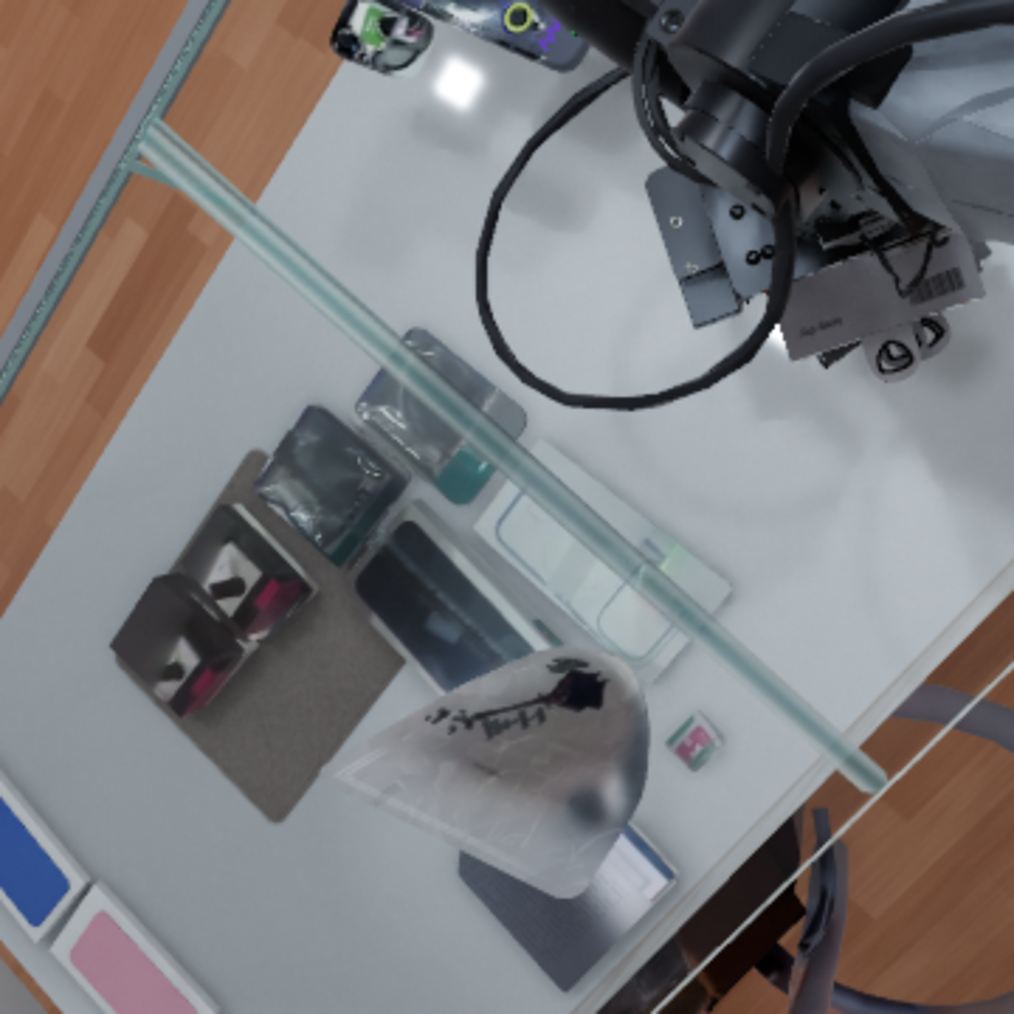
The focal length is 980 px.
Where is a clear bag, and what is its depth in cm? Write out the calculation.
Location: (547, 753)
Opposite edges: (450, 844), (549, 647)
Apparent span = sqrt((549 - 450)**2 + (844 - 647)**2) = 220 px
Actual span ~ 13.8 cm
Distance = focal length * actual span / apparent span = 980 * 13.8 / 220 = 61.5 cm
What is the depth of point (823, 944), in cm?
115.8
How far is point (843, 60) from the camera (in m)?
0.179
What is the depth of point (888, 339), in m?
0.468
